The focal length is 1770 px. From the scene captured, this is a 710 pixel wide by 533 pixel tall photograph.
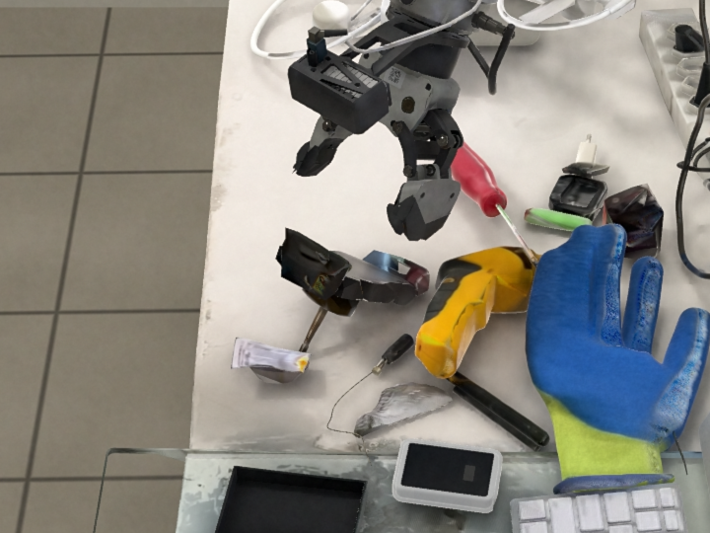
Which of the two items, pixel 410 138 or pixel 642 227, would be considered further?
pixel 642 227

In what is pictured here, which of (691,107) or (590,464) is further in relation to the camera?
(691,107)

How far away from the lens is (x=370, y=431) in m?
1.29

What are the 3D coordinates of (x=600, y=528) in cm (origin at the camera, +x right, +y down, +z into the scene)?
(16.5, 17.6, 119.0)

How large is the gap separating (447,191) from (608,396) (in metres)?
0.19

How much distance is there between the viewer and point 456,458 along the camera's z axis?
1239 millimetres

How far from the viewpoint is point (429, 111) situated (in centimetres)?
128.0

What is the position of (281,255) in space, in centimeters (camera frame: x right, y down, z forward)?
(-5.5, -0.9, 132.9)

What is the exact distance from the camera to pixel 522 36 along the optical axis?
1627mm

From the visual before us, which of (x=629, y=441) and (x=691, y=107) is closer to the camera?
(x=629, y=441)

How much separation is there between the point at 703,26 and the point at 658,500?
18.28 inches

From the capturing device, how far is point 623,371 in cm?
128.6

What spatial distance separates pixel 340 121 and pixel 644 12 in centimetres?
52.7

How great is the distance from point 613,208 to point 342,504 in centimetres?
35.6

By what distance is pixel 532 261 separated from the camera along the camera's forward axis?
1.35m

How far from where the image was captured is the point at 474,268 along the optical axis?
1357 mm

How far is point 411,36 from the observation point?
1.20 m
